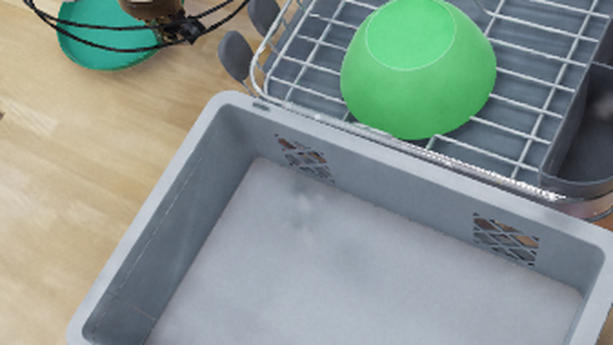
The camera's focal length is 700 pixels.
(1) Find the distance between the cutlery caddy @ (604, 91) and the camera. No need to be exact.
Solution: 61 cm
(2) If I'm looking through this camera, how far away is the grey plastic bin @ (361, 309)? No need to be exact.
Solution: 69 cm
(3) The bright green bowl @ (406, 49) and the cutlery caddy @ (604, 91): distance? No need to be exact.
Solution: 17 cm
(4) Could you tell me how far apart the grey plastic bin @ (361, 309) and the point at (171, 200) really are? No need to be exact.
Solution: 21 cm
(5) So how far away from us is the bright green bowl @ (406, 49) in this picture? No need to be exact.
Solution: 67 cm
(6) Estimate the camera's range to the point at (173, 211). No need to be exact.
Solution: 69 cm
